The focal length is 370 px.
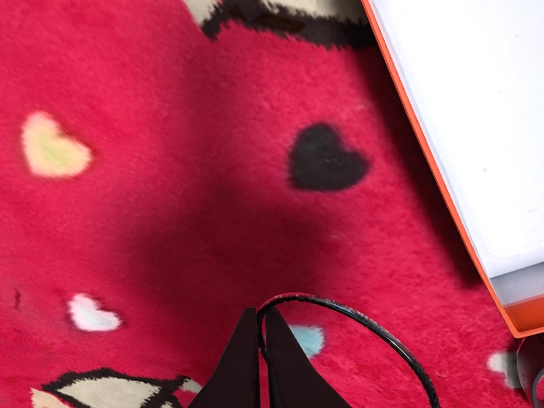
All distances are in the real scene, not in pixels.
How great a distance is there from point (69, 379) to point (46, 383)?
0.72 inches

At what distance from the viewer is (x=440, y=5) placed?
120 mm

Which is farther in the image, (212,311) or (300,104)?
(212,311)

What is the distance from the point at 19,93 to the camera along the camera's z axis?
0.155 meters

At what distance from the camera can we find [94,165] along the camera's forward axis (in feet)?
0.553

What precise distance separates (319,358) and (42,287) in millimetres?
162

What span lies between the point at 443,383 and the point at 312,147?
0.513 feet

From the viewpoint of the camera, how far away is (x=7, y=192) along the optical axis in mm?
179

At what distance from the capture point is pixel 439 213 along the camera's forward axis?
16.1cm

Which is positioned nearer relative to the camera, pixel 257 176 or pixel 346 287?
pixel 257 176

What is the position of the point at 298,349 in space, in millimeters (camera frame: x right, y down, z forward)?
(6, 30, 77)

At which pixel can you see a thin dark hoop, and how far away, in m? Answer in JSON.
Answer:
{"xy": [406, 355], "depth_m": 0.076}

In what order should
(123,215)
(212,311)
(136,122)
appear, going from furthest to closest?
(212,311)
(123,215)
(136,122)

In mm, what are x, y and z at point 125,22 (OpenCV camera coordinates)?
(-54, -67, 137)

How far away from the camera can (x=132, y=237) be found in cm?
18.4

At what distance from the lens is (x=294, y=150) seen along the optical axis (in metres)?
0.154

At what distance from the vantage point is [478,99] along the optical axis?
132 millimetres

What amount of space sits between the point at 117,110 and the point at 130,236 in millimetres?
63
